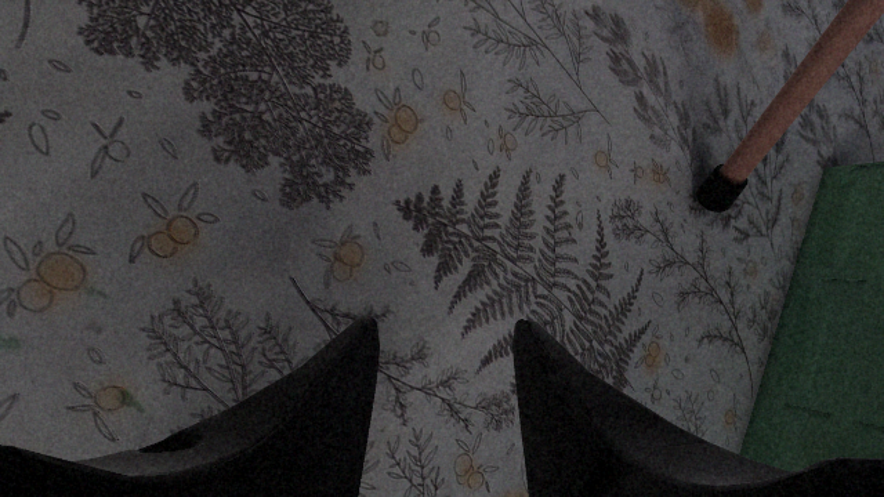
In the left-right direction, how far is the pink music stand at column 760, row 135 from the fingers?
148 millimeters right
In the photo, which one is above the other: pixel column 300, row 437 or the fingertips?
the fingertips
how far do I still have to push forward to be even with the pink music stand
143 millimeters
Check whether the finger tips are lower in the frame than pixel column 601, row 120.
yes
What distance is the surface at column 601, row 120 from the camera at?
290 millimeters
